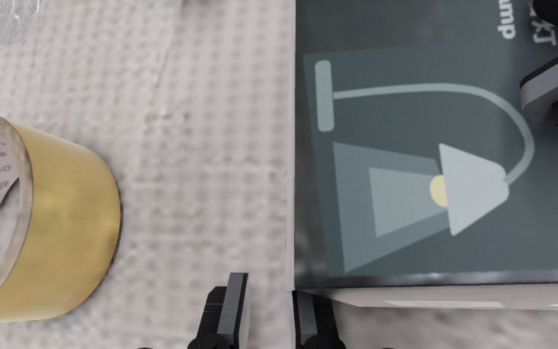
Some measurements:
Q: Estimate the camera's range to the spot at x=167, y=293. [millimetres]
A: 224 millimetres
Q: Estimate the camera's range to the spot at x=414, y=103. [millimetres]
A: 132 millimetres
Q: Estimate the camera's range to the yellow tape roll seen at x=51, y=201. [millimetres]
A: 199 millimetres
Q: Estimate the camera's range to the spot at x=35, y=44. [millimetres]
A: 291 millimetres
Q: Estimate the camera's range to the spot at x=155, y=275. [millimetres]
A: 228 millimetres
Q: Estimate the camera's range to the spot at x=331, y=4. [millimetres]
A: 148 millimetres
